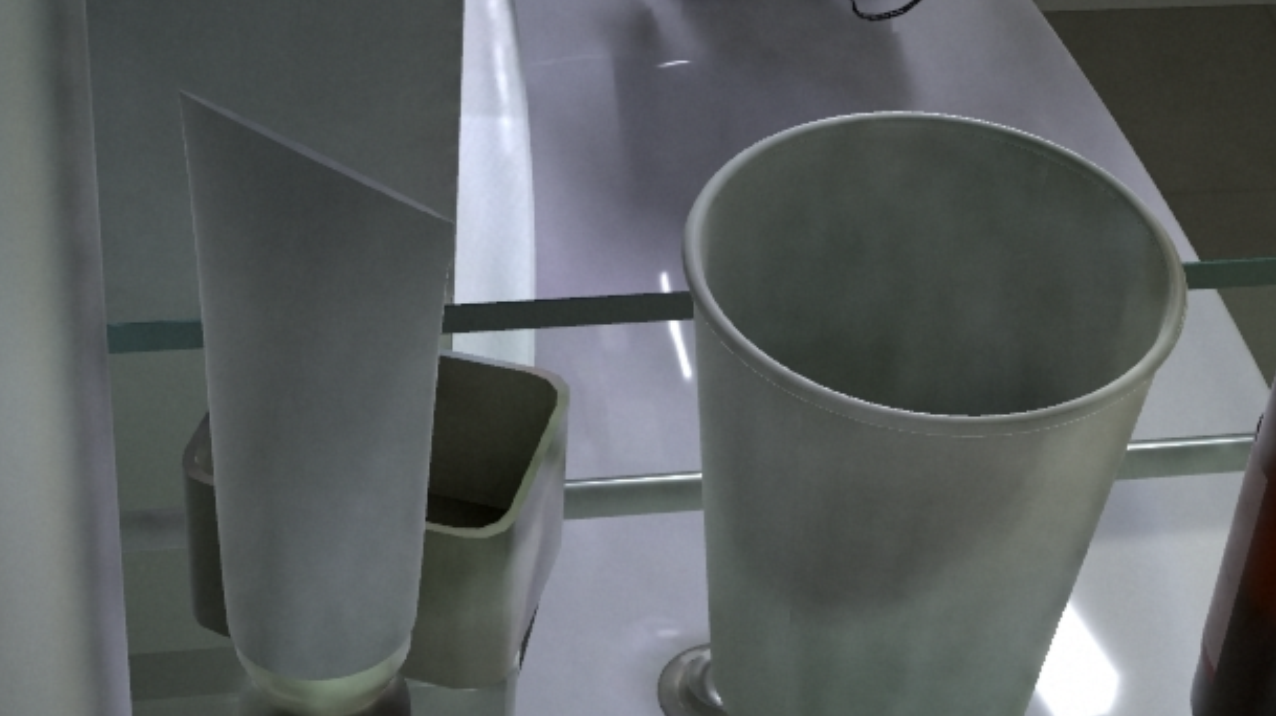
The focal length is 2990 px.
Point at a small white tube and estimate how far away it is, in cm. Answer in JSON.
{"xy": [283, 233], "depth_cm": 36.1}
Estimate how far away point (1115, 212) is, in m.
0.42
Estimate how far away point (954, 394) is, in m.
0.45
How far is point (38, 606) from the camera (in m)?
0.32
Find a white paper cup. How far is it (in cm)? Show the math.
Position in the image: (847, 495)
Opposite edges: (696, 363), (1095, 527)
Span in the image = √((1095 - 696)² + (527 - 363)²) = 431 px
Physical span ≈ 5.9 cm
Distance from the camera = focal length × physical span / span in the image = 2990 × 5.9 / 431 = 40.9 cm
